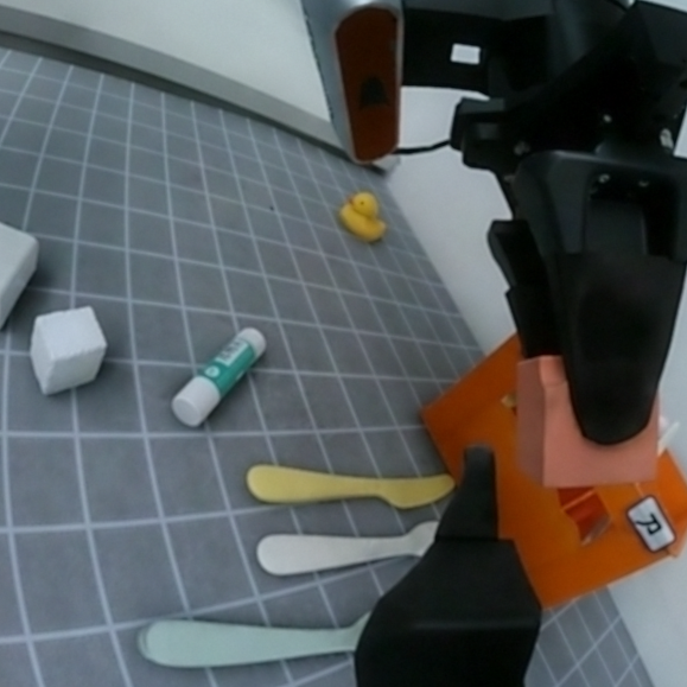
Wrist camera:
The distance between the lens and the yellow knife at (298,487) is 26.5cm.
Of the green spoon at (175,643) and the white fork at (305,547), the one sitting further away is the white fork.
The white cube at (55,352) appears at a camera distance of 19.8cm.
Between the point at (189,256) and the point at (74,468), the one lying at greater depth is the point at (189,256).
